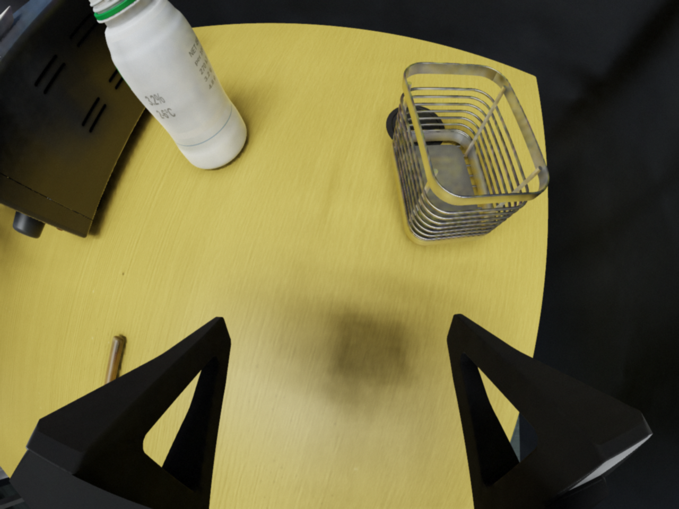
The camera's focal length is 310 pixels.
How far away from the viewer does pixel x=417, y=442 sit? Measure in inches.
around 8.1 inches
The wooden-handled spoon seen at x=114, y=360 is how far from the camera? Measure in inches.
around 8.6 inches
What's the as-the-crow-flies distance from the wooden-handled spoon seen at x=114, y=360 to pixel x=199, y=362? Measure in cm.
around 22.6 centimetres
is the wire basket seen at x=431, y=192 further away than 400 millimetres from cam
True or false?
false
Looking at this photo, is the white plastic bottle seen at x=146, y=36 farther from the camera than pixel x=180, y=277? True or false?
false
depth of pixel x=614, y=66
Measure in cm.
around 35.7 centimetres
